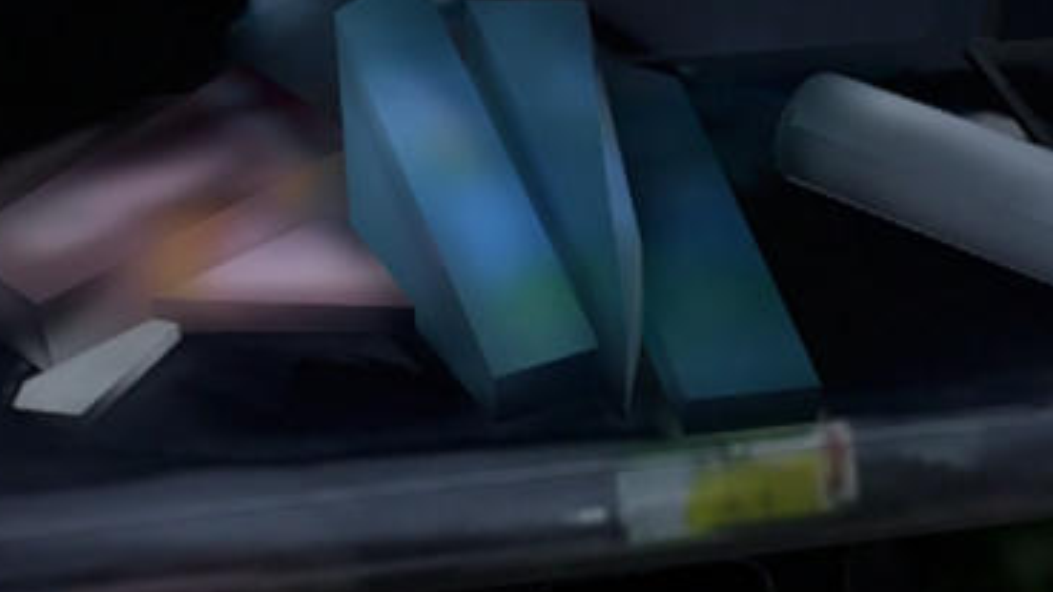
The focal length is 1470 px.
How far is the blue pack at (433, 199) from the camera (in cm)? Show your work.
Real size ≈ 18.1 cm
Edge pixels: (342, 8), (536, 411)
Size in the image = √((536 - 342)² + (411 - 8)²) = 447 px
Depth = focal length · real size / size in the image = 1470 · 18.1 / 447 = 59.5 cm
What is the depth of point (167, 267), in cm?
59.9
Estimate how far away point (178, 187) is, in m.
0.62
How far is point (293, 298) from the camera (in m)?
0.60
